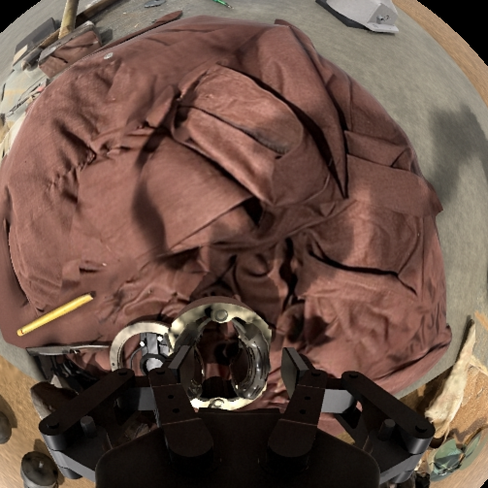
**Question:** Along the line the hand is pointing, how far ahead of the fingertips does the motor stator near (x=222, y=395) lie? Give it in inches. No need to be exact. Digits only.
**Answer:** 1

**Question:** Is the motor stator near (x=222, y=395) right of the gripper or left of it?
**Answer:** left

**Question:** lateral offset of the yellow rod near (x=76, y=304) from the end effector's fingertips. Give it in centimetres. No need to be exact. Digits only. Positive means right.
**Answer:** -18

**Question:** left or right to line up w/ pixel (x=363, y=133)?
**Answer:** right

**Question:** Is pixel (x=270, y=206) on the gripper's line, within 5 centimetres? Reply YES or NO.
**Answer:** NO

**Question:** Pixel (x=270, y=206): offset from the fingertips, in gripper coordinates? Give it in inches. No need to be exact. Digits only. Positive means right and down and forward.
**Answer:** [1, -5, 3]

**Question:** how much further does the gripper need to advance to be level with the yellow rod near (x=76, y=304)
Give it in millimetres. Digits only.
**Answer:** 70

